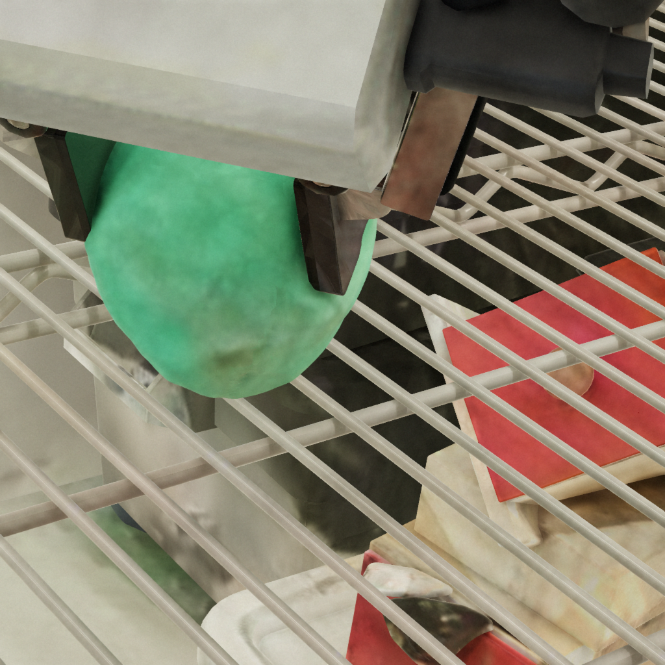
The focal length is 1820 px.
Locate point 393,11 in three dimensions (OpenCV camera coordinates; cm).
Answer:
(0.6, -3.4, 19.3)

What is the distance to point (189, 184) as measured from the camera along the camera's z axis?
379mm

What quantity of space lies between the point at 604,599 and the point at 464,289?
0.467 metres

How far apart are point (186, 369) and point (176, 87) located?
0.207 m

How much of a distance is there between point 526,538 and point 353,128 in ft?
2.369

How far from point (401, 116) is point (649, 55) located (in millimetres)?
28

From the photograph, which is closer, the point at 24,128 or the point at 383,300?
the point at 24,128

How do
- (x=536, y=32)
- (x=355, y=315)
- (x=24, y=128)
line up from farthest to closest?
(x=355, y=315) → (x=24, y=128) → (x=536, y=32)

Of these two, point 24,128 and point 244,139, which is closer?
point 244,139

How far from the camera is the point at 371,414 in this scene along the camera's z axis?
462 mm

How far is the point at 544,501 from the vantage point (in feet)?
1.404

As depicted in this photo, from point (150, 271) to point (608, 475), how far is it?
5.04 inches

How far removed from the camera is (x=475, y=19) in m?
0.199

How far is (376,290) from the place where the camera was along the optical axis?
1283 mm

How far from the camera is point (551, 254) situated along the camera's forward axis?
1.384 m

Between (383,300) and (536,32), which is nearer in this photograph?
(536,32)

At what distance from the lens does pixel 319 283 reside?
385 millimetres

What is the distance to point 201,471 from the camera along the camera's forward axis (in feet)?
1.417

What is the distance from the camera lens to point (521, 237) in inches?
53.14

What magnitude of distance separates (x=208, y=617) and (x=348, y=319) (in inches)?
11.83

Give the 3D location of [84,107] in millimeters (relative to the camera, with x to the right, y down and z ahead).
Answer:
(-28, -25, 202)

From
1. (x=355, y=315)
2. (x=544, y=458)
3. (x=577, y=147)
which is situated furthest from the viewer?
(x=355, y=315)

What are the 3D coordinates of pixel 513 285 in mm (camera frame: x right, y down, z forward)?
(137, -36, 1376)
